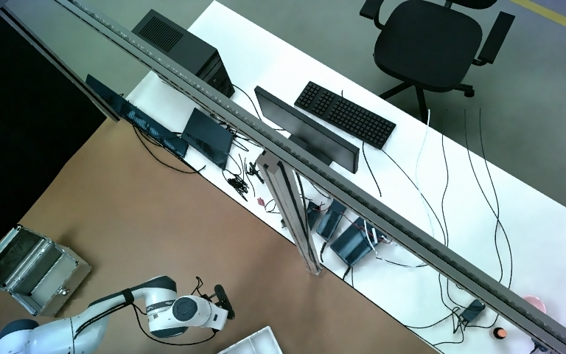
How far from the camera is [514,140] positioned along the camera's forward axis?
8.771ft

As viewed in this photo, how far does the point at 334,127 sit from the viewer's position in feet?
6.728

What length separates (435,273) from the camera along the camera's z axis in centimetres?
180.3

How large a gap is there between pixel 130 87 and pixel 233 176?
1444 mm

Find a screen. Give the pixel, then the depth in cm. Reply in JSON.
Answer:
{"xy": [318, 142], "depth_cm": 183.2}

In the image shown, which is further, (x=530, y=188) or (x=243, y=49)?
(x=243, y=49)

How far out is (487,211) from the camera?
1856mm

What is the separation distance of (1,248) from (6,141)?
0.401m

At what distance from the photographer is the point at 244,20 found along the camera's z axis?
2.293 metres

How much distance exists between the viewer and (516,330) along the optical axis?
1705 mm

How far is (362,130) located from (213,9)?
0.980 metres

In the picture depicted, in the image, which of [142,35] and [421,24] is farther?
[421,24]

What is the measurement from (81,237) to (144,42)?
1434 millimetres

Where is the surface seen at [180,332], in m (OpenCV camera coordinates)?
(-0.305, 0.461, 1.408)

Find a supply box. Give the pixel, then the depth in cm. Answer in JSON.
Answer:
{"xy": [353, 248], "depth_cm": 183.1}

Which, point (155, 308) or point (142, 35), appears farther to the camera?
point (142, 35)

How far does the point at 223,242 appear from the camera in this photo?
193.7cm

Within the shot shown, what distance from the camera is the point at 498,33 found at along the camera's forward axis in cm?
212.8

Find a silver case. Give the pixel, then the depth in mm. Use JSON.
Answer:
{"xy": [60, 274], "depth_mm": 1969}

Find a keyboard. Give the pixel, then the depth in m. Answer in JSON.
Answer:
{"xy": [337, 109], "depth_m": 2.056}

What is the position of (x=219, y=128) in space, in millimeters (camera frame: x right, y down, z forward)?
(-277, -212, 2082)
